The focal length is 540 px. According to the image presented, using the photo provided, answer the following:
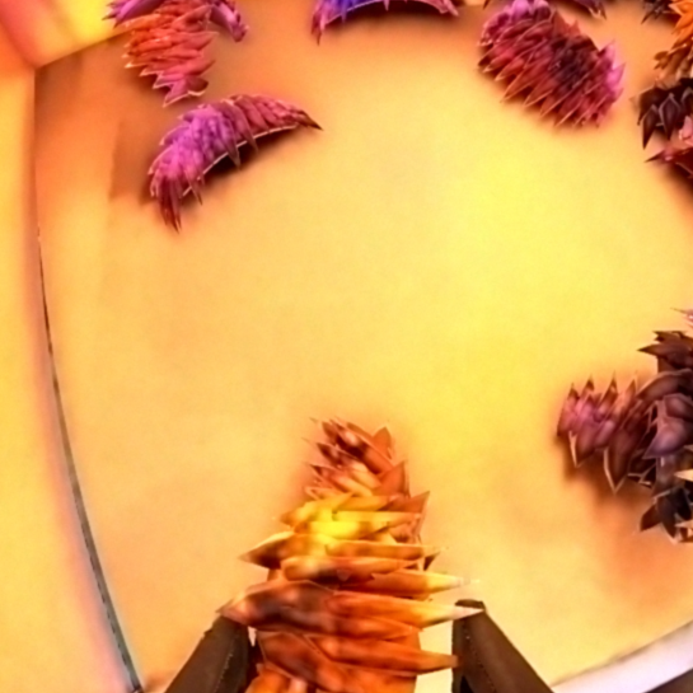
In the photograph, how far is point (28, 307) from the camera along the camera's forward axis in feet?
0.61

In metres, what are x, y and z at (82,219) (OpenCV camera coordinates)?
(-0.107, -0.053, 0.200)

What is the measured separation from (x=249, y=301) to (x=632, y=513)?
6.07 inches

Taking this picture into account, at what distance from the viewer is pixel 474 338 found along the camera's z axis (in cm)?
18.2

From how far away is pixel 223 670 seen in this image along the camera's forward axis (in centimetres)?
7.2

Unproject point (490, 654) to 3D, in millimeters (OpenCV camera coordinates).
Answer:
(22, 47, 73)

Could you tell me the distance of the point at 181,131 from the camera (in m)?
0.18

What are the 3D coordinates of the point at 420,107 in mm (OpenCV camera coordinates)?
(30, -98, 207)

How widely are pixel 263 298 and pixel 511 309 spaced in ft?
0.28

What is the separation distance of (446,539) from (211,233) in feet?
0.45

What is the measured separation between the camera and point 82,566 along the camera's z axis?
0.17 metres

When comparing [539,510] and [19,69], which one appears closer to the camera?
[539,510]

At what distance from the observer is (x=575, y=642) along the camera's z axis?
0.15 meters

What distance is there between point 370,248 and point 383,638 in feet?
0.46

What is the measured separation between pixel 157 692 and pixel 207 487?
0.08m

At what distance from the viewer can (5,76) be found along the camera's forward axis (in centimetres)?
19.3

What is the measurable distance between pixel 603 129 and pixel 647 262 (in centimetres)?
6.3

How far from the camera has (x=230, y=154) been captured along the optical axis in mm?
176

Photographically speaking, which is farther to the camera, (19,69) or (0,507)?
(19,69)

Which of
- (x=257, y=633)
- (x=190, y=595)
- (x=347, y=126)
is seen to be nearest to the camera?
(x=257, y=633)

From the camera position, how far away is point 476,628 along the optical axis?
80 millimetres

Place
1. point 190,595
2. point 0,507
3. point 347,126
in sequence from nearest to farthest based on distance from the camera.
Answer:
1. point 0,507
2. point 190,595
3. point 347,126
